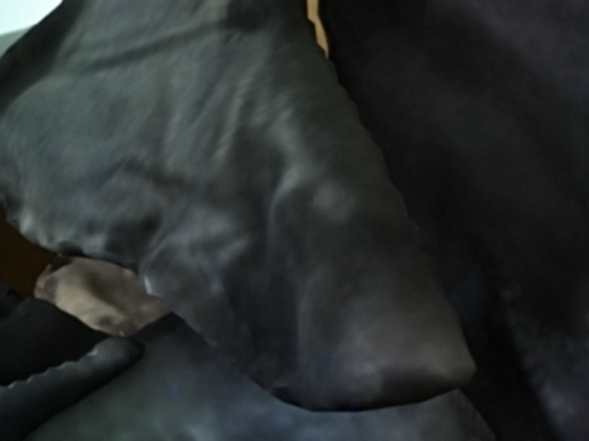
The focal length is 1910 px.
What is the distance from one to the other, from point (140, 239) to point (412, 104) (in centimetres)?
15.8

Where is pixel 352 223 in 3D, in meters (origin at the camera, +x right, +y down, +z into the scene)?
(0.018, 0.001, 0.593)

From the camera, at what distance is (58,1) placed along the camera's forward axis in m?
1.848

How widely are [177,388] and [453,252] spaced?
14.6 centimetres

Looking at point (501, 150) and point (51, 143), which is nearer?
point (501, 150)

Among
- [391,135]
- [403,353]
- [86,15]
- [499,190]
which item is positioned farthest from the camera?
[86,15]

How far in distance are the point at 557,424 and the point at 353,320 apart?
0.544ft

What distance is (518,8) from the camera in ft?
2.486

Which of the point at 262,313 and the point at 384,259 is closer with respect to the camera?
the point at 384,259

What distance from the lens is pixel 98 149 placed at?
778 mm

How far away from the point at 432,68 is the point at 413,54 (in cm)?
1.5

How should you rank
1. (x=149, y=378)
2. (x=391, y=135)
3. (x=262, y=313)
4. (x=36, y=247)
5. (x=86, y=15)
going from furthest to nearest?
(x=36, y=247), (x=86, y=15), (x=391, y=135), (x=149, y=378), (x=262, y=313)

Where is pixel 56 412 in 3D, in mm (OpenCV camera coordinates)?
(-84, 68, 675)

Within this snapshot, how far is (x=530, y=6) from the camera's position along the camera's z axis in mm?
753

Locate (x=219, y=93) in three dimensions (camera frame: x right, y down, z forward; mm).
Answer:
(-28, -48, 713)

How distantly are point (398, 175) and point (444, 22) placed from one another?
6.7 centimetres

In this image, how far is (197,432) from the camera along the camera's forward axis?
2.230 feet

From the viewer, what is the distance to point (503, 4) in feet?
2.507

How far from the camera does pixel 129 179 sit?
2.390ft

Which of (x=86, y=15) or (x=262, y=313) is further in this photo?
(x=86, y=15)

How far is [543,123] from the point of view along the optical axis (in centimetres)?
75.6

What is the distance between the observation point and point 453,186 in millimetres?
777

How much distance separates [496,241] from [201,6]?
162 millimetres
